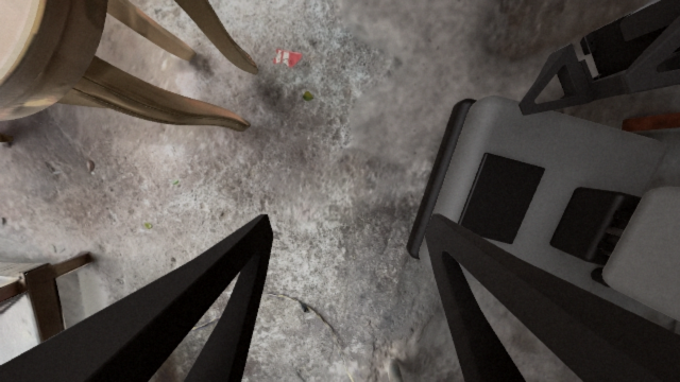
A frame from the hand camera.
the spot at pixel (575,119) vs the electric cord at (306,308) nearer: spot at pixel (575,119)
farthest of the red white scrap at (287,57) and the spot at pixel (44,81): red white scrap at (287,57)
depth at the spot at pixel (33,327) (centimetres): 60.4
depth of the spot at pixel (644,62) (centimetres): 13.4
the spot at pixel (551,159) distance from viewpoint (centimetres): 47.2
farther one between the spot at pixel (148,98) and the spot at pixel (449,298): spot at pixel (148,98)
